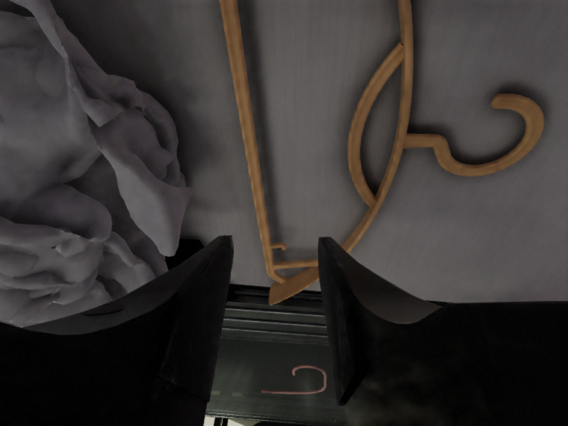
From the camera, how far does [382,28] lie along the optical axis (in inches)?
7.30

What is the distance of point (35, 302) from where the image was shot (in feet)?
0.759

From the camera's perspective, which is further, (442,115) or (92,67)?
(442,115)

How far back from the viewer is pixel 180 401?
0.089 m

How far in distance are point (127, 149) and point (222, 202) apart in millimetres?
112

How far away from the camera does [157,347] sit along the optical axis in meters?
0.073

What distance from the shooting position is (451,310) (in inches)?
1.24

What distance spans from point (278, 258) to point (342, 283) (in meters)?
0.268

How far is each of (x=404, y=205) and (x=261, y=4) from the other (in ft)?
0.627

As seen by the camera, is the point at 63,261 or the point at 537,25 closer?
the point at 537,25

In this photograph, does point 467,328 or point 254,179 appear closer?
point 467,328

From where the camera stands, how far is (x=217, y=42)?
0.199 metres

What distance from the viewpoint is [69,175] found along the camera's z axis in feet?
0.705

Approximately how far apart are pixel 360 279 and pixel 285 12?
16.4cm

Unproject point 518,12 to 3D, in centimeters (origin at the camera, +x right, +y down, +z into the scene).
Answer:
(12.7, -10.8, 17.5)

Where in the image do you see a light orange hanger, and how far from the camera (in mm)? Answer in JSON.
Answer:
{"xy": [532, 121], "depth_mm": 208}

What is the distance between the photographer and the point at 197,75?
215 mm

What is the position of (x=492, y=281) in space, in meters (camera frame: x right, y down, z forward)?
(0.227, 0.074, 0.350)
